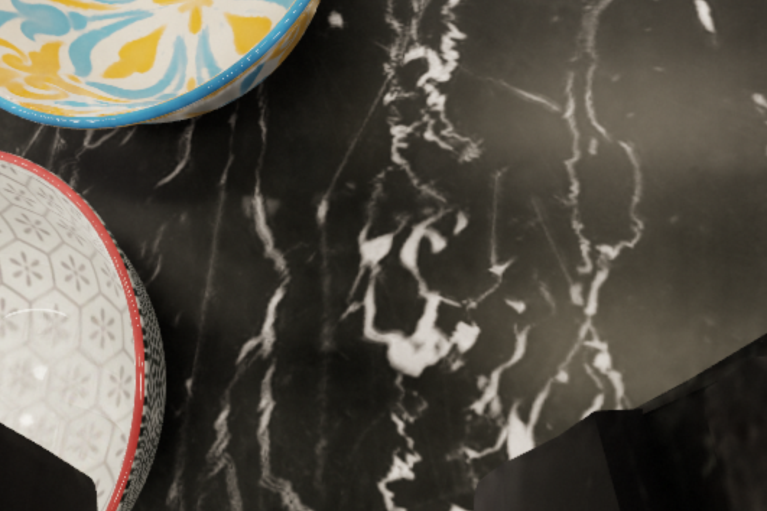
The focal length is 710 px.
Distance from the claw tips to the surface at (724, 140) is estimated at 149 mm.
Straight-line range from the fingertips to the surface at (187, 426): 118 mm.
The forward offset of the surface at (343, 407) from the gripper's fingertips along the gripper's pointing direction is 91 mm.
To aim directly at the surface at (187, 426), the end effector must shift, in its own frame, down.
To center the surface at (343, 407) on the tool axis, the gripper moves 9 mm right and 45 mm down.
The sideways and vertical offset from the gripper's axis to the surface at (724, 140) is 107 mm right and 26 mm up.
